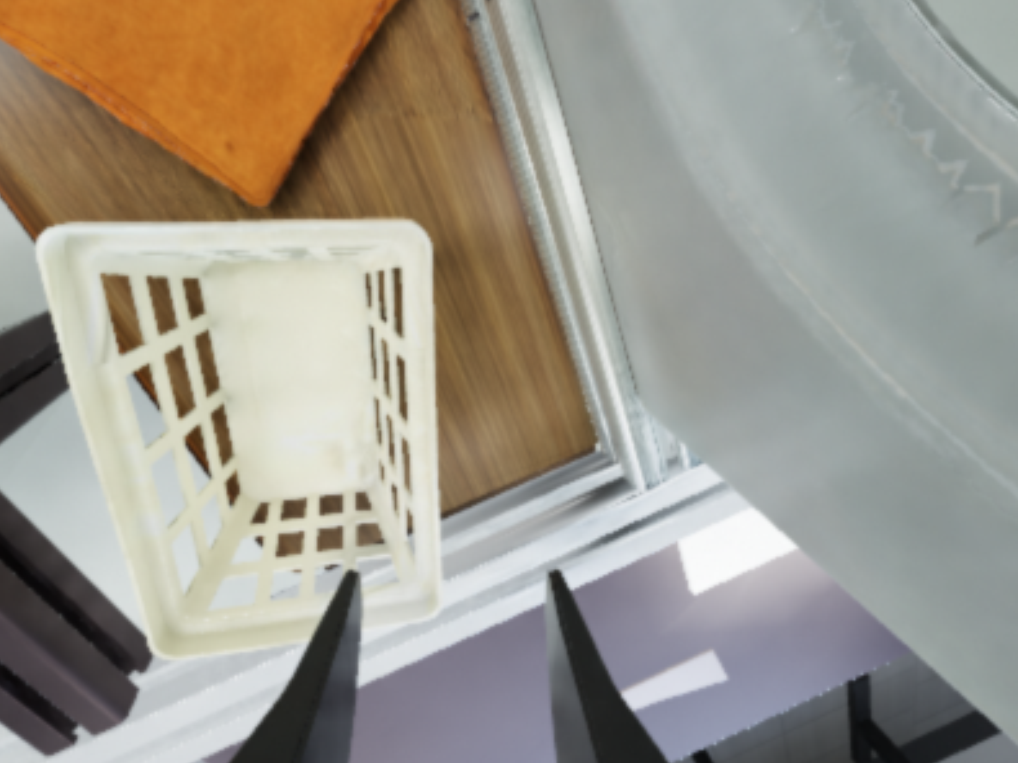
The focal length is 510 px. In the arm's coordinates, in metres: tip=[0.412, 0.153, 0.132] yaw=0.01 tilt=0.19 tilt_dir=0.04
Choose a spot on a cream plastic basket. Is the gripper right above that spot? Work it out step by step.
Cream plastic basket: pixel (305, 341)
Going straight down, the gripper lands at: (422, 443)
Error right in the image ≈ -0.042 m
Error up in the image ≈ 0.021 m
Image right, in the arm's axes = (cos(yaw), sin(yaw)) = (cos(0.01), sin(0.01)) = (1.000, 0.010)
Image up, in the arm's axes = (-sin(yaw), cos(yaw)) = (-0.010, 1.000)
Move = error right × image right + error up × image up = -0.042 × (1.000, 0.010) + 0.021 × (-0.010, 1.000) = (-0.042, 0.021) m
New position = tip + move = (0.412, 0.153) + (-0.042, 0.021) = (0.370, 0.174) m
Length of the move = √((-0.042)² + 0.021²) = 0.047 m
Lined up (within 0.02 m)? 0.047 ≥ 0.02, so no
